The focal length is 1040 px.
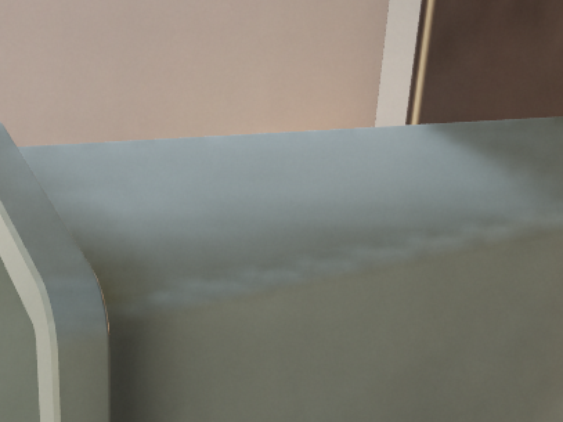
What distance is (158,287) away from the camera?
0.121m

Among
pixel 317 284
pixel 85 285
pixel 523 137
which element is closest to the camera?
pixel 85 285

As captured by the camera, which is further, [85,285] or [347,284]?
[347,284]

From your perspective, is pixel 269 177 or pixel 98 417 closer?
pixel 98 417

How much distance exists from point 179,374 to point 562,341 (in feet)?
0.240

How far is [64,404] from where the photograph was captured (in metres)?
0.110

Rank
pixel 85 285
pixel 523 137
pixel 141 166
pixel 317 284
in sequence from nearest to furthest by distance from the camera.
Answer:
1. pixel 85 285
2. pixel 317 284
3. pixel 141 166
4. pixel 523 137

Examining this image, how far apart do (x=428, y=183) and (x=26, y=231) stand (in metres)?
0.067

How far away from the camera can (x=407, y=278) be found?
0.141m

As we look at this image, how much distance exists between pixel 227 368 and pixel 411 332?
0.031 m

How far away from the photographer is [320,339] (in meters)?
0.136

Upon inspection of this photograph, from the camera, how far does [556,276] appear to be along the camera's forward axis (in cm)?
16.1

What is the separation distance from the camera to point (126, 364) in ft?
0.392

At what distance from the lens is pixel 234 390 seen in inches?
5.17

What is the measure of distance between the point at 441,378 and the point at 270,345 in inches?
1.40

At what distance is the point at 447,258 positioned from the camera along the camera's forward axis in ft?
0.473

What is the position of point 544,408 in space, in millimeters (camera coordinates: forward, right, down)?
(175, 44, 33)

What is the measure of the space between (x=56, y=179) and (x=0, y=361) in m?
0.040

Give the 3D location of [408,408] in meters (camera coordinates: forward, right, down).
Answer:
(0.154, 0.019, 0.029)

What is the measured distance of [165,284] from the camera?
0.121 metres

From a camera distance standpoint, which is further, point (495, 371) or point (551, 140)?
point (551, 140)

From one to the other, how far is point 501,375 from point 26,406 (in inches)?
3.07

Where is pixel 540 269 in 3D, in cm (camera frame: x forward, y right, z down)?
(15.8, 3.9, 0.9)
